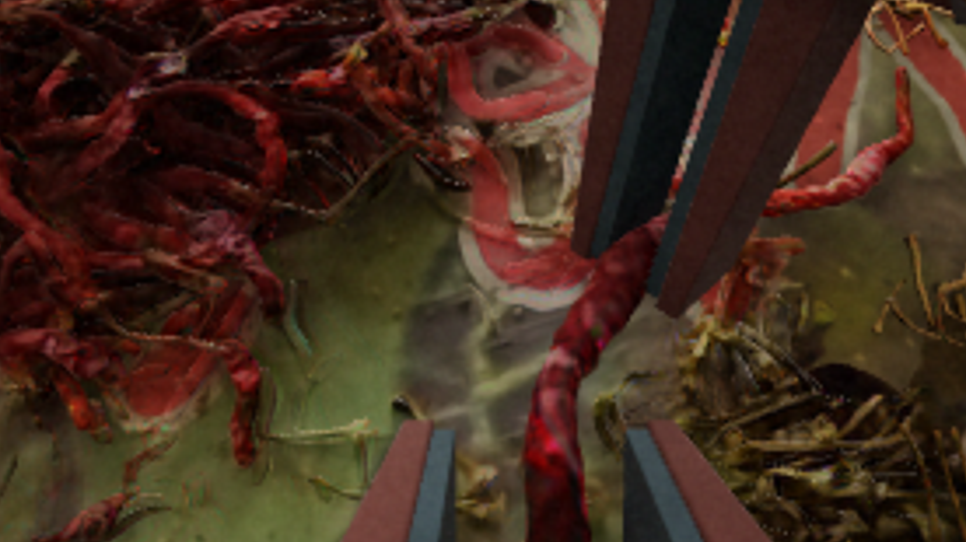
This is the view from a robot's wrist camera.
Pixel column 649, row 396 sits 17.3 centimeters from the gripper's fingertips.
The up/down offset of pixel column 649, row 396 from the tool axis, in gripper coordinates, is 4.3 centimeters down.
